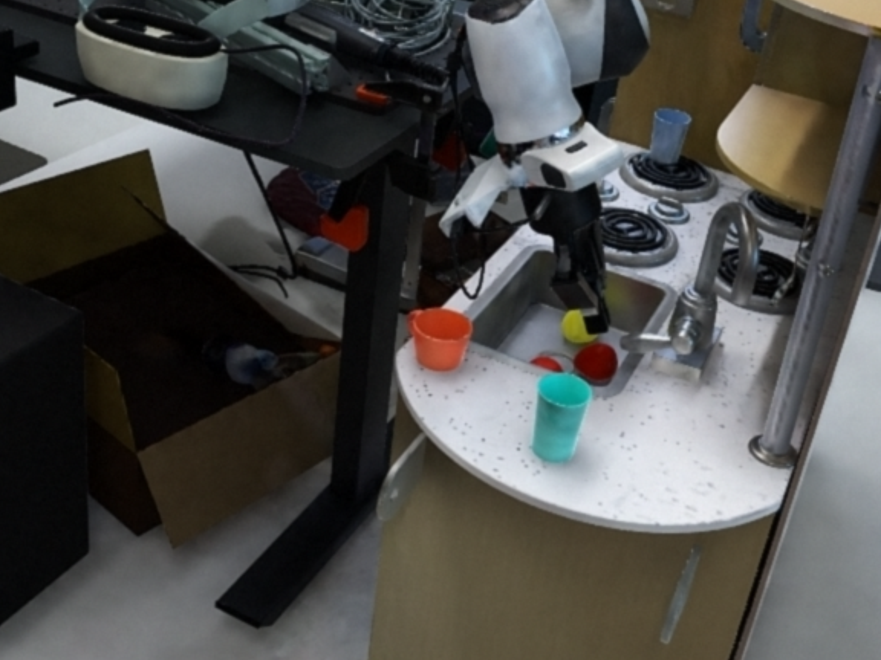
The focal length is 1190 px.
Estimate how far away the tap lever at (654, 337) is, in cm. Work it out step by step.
True span ~ 7.8 cm
Edges: (621, 337), (700, 337)
Span in the image = 700 - 621 = 79 px
Distance = focal length * true span / span in the image = 1190 * 7.8 / 79 = 117.5 cm
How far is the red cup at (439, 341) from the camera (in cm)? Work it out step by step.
True span ~ 6.5 cm
Edges: (439, 308), (439, 371)
Span in the image = 371 - 308 = 63 px
Distance = focal length * true span / span in the image = 1190 * 6.5 / 63 = 122.8 cm
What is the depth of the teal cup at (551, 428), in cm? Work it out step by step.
True span ~ 7.8 cm
Edges: (542, 459), (569, 374)
Span in the image = sqrt((569 - 542)**2 + (459 - 374)**2) = 89 px
Distance = focal length * true span / span in the image = 1190 * 7.8 / 89 = 104.3 cm
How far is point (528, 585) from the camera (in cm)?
126.8
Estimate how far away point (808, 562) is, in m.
1.806
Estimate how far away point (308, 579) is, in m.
1.636
